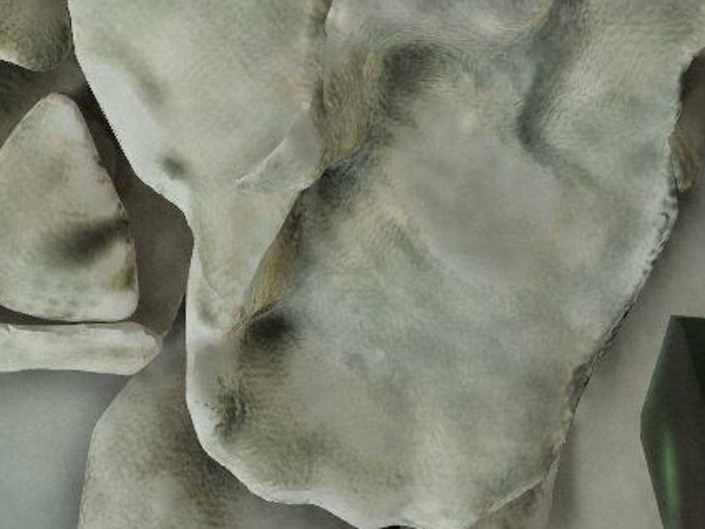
hand lined up w/ the point at column 85, row 516 to within 5 cm? (yes/no)
Answer:
no
Does the hand's line of travel pass the point at column 682, row 249 at a distance of 5 cm or less? (yes/no)
Answer:
no
How far is the point at column 151, row 85 from my fingertips? (in cm)
Answer:
I'd put it at 6.3 cm.
What is the depth gap between the gripper fingertips and the point at column 85, row 516, along the approach direction only? (in cm)
Answer:
1.5 cm from the fingertips.
